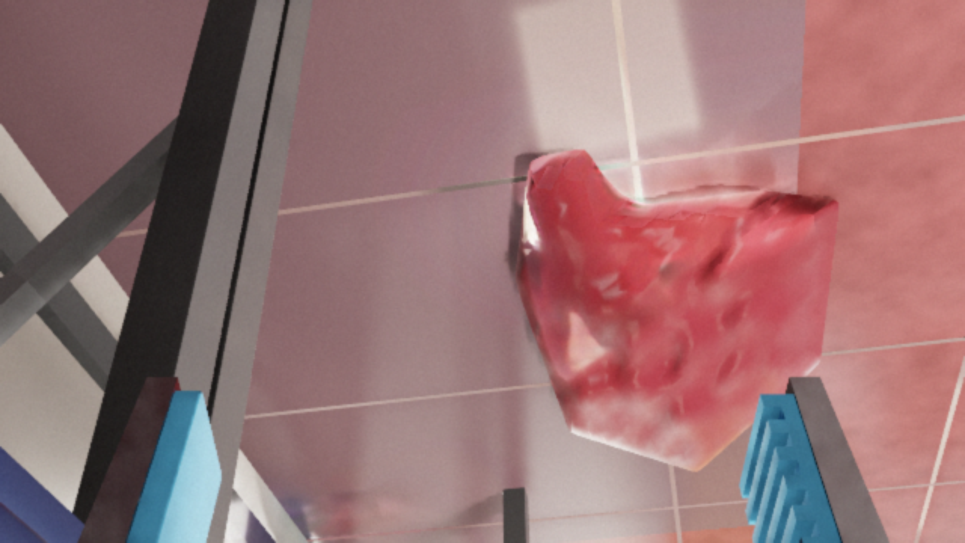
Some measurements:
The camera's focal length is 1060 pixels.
1. How far from the camera would you say the spot at pixel <79, 500> is? Round it.
That's 50 centimetres.
2. How far forward must the end effector still travel before its fingertips come level with the spot at pixel <30, 527>? Round it.
17 centimetres.
3. my fingertips and the spot at pixel <95, 447>, less than 20 centimetres apart?
No
4. Please report the left/right offset of the spot at pixel <30, 527> from the gripper. Round it.
From here, 18 centimetres left.
